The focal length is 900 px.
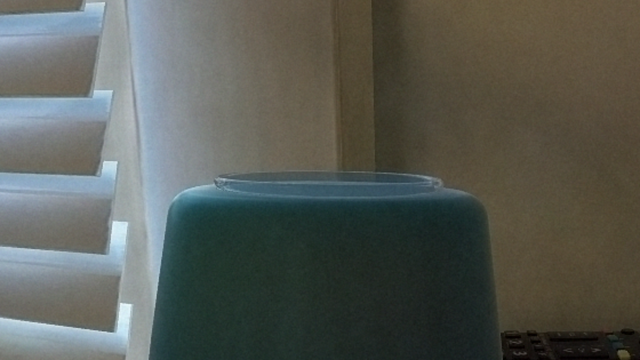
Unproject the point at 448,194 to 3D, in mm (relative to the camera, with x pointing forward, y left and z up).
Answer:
(155, -22, -3)

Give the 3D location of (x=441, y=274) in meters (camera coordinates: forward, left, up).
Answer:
(0.140, -0.019, -0.015)

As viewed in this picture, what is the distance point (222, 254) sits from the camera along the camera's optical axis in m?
0.140

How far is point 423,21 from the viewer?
493 mm

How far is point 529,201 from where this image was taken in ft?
1.576

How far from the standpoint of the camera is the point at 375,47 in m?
0.507

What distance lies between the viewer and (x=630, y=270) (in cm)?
46.1

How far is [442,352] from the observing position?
13.9 centimetres

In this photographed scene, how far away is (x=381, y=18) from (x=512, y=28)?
2.91 inches

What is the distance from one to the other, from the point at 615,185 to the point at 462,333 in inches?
13.52

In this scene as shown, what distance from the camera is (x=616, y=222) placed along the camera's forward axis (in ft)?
1.513

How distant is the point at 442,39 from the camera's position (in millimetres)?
489

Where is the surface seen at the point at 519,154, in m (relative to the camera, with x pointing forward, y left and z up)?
(0.479, -0.107, 0.013)

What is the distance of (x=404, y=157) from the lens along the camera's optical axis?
20.04 inches
